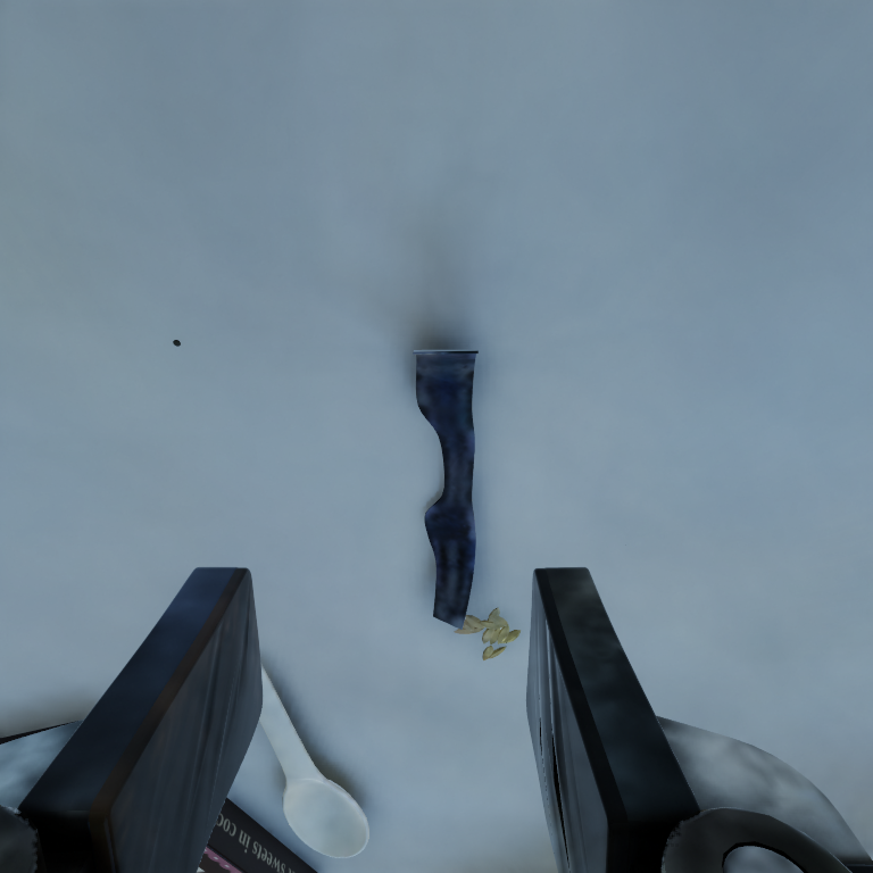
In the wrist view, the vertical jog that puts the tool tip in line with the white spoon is 187 mm down.
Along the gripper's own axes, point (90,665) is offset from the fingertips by 114 mm left, 87 mm down and 109 mm forward.
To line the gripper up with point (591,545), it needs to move 48 mm right.
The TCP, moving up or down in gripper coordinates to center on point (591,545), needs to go 27 mm down.
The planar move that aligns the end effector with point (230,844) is 81 mm left and 186 mm down.
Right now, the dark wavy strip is 82 mm from the gripper tips.
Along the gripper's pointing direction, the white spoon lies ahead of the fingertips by 131 mm.
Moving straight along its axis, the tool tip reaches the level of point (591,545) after 81 mm.
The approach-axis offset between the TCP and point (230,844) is 125 mm.
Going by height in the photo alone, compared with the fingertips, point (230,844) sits lower.
